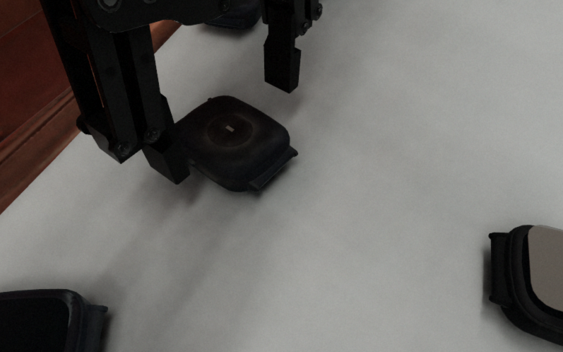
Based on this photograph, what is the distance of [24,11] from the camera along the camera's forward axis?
0.138m

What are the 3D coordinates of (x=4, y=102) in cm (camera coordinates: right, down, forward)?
(-11.1, -2.9, 14.3)

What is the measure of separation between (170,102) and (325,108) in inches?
3.31

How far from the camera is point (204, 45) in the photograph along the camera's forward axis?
22.7 cm

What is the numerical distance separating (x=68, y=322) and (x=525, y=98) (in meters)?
0.242

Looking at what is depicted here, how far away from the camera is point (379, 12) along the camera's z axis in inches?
10.04

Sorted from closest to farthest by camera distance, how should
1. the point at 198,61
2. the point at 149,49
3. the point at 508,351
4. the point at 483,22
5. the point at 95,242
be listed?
the point at 149,49 → the point at 508,351 → the point at 95,242 → the point at 198,61 → the point at 483,22

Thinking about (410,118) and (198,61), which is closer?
(410,118)

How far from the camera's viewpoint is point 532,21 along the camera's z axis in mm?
251

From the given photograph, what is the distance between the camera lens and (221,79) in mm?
207

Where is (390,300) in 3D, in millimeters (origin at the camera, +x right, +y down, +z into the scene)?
(41, 47, 129)

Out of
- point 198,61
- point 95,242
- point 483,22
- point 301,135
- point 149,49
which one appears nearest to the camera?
point 149,49

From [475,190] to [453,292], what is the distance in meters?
0.053

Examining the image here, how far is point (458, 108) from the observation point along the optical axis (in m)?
0.195

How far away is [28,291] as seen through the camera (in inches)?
4.54

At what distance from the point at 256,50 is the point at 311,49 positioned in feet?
0.115

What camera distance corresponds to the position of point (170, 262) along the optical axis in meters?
0.137

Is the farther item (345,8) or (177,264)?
(345,8)

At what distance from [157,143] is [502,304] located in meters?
0.132

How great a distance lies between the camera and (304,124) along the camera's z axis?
185 mm

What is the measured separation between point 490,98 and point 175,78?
179 mm

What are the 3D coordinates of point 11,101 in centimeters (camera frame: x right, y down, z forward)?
(-11.1, -3.0, 14.6)

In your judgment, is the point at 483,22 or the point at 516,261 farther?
the point at 483,22
